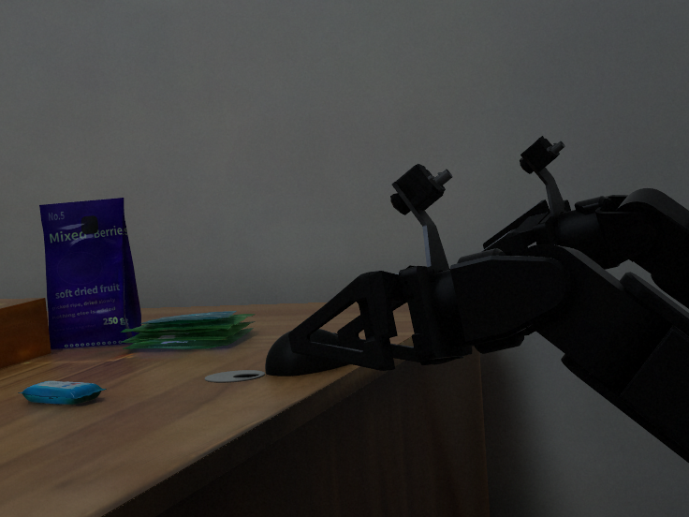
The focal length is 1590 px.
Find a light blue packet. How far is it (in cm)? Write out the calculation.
Position in the image: (72, 395)
Edges: (18, 392), (100, 392)
Size in pixels = 100 - 18 = 82 px
True size ≈ 9.3 cm
Distance = focal length · true size / size in pixels = 1590 · 9.3 / 82 = 180.3 cm
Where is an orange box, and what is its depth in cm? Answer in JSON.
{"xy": [14, 343], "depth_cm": 202.8}
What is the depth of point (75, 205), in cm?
214.7
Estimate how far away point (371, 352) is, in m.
1.079
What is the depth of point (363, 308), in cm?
108.8
